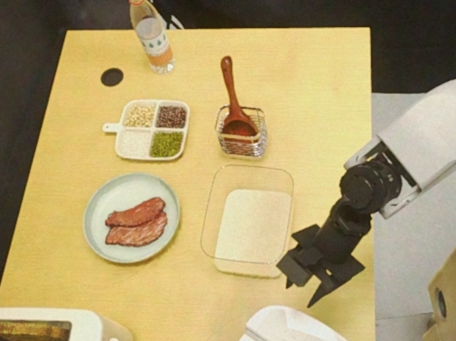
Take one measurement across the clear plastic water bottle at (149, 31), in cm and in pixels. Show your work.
Actual size ≈ 6.2 cm
Edge pixels: (137, 36), (163, 26)
Size in the image = √((163 − 137)² + (36 − 26)²) = 28 px
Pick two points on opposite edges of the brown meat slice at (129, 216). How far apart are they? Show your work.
Actual size ≈ 13.4 cm
Edge pixels: (105, 225), (165, 205)
Size in the image = √((165 − 105)² + (225 − 205)²) = 63 px
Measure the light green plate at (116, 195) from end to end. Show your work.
Actual size ≈ 20.7 cm
Edge pixels: (83, 217), (179, 217)
Size in the image = 179 − 83 = 96 px
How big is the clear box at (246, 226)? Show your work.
Actual size ≈ 21.8 cm
Edge pixels: (240, 274), (254, 166)
Size in the image = √((254 − 240)² + (274 − 166)²) = 109 px
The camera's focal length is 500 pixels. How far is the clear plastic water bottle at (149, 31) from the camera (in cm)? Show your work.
Depth = focal length × actual size ÷ size in the image = 500 × 6.2 ÷ 28 = 110.7 cm
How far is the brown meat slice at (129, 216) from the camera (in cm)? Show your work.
Depth = focal length × actual size ÷ size in the image = 500 × 13.4 ÷ 63 = 106.3 cm
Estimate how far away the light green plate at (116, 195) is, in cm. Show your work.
Depth = focal length × actual size ÷ size in the image = 500 × 20.7 ÷ 96 = 107.8 cm
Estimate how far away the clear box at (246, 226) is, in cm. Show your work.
Depth = focal length × actual size ÷ size in the image = 500 × 21.8 ÷ 109 = 100.0 cm
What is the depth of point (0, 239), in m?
1.185
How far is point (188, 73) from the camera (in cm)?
124.2
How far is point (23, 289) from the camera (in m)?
1.060
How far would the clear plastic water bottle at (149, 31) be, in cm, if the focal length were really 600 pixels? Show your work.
Depth = focal length × actual size ÷ size in the image = 600 × 6.2 ÷ 28 = 132.9 cm
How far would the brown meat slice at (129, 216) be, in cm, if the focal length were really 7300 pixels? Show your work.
Depth = focal length × actual size ÷ size in the image = 7300 × 13.4 ÷ 63 = 1552.7 cm
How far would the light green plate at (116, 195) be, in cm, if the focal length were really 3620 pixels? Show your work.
Depth = focal length × actual size ÷ size in the image = 3620 × 20.7 ÷ 96 = 780.6 cm
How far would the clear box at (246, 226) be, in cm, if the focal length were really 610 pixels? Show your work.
Depth = focal length × actual size ÷ size in the image = 610 × 21.8 ÷ 109 = 122.0 cm
